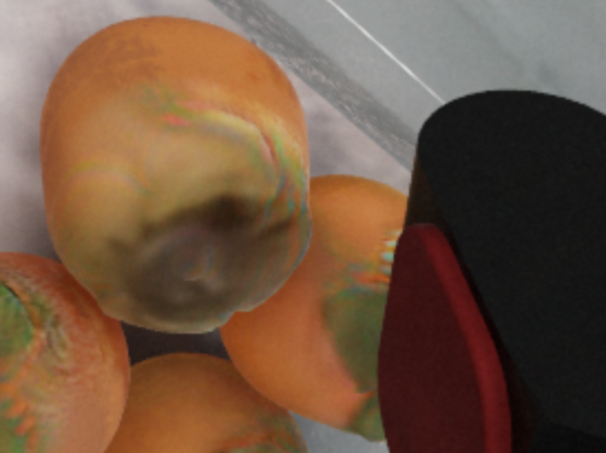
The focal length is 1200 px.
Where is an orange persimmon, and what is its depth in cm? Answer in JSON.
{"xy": [182, 175], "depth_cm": 16.2}
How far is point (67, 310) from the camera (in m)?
0.18
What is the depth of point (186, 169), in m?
0.16
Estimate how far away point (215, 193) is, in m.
0.16
